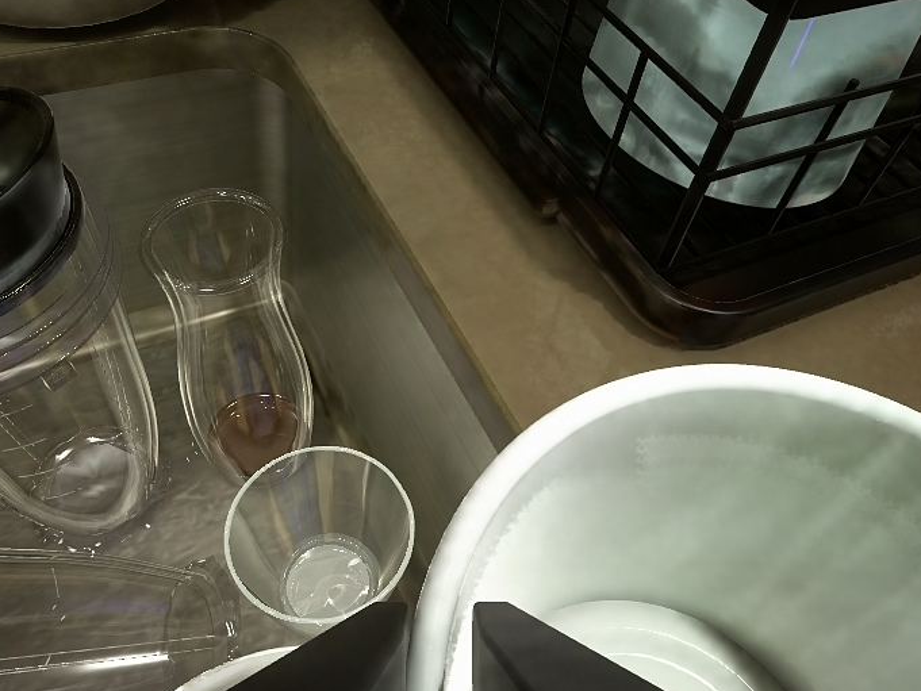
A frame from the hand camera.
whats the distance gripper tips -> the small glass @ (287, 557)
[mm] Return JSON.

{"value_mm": 294}

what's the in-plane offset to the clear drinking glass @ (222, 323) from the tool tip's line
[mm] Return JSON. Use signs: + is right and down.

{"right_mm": -81, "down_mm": -28}

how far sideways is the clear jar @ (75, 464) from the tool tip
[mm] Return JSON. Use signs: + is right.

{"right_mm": -143}

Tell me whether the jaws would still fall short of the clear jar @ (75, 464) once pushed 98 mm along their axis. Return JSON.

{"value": true}

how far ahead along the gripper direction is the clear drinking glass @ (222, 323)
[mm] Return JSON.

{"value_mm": 213}

